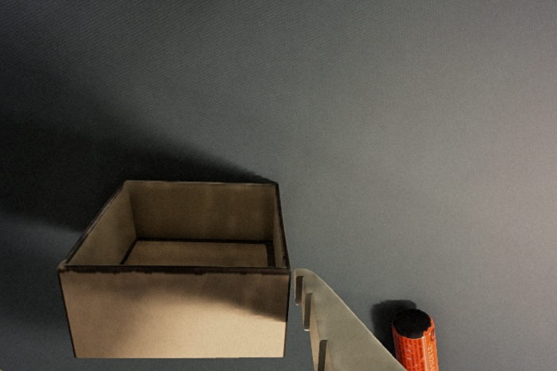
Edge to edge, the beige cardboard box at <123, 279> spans 6.5 cm.
